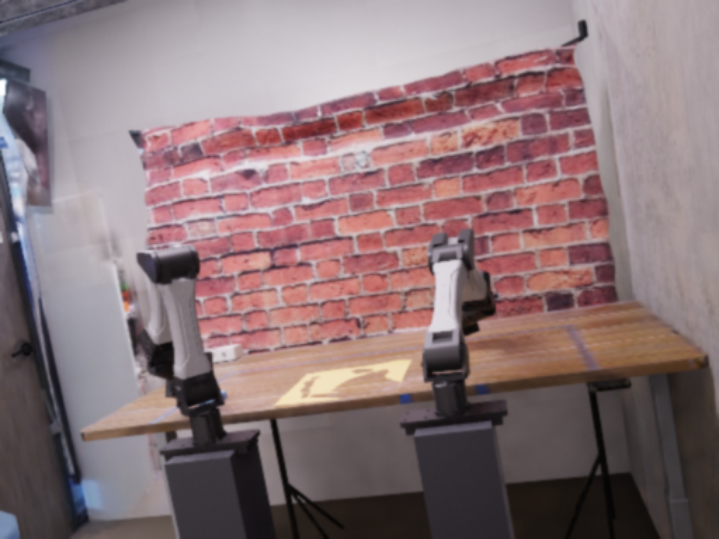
### Do you think the pale yellow sheet at (395, 374) or point (238, 345) is closer to the camera?
the pale yellow sheet at (395, 374)

### I wonder if point (530, 118) is further away from the camera than point (489, 6).
no

### What's the range from the camera to point (476, 177)?
214 centimetres

### Find the depth of point (113, 375).
327 centimetres

### Determine whether point (86, 263) is located at a distance greater than 200 centimetres from the camera.
yes

### How far away does point (455, 411) sit from the point where this was shot?
121 centimetres

